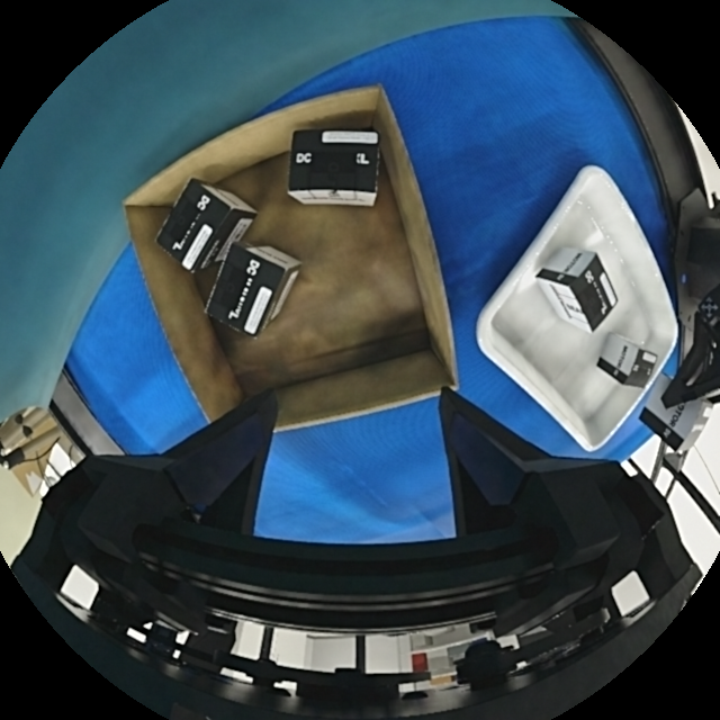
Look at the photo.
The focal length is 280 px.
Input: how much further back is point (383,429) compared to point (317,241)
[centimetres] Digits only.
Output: 8.1
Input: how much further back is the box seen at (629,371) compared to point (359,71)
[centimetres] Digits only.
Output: 5.4
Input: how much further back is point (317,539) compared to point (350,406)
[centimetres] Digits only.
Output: 18.8
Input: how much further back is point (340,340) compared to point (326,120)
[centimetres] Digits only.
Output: 10.6
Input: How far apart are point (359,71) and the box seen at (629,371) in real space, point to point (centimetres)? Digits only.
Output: 40.9
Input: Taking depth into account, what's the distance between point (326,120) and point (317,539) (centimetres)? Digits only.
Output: 53.8
